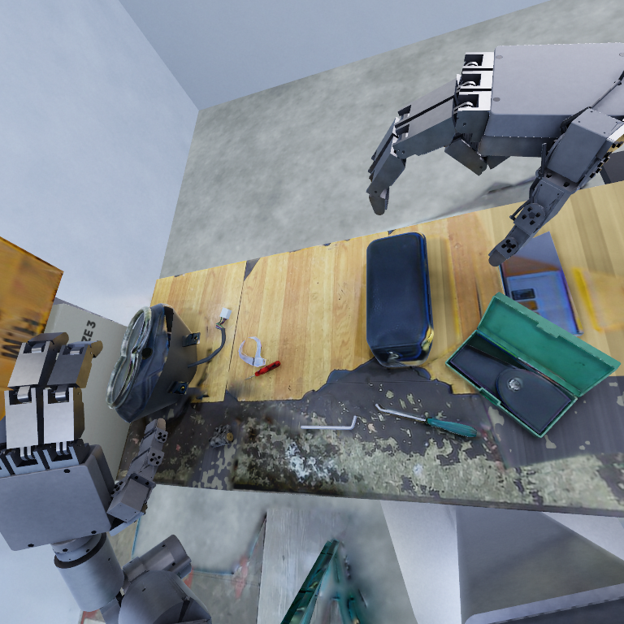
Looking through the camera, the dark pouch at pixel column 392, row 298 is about 0.445 m away.
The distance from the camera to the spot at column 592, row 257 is 0.398 m.
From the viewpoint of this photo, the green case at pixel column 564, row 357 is 0.323 m away.
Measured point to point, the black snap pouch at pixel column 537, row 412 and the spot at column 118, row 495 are 0.512 m apart.
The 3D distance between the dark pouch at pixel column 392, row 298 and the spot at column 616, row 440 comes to 0.323 m.
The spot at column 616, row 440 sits 0.295 m from the camera.
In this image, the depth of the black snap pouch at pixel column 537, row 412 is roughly 0.329 m.
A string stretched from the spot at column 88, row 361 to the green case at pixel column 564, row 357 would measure 0.557 m.
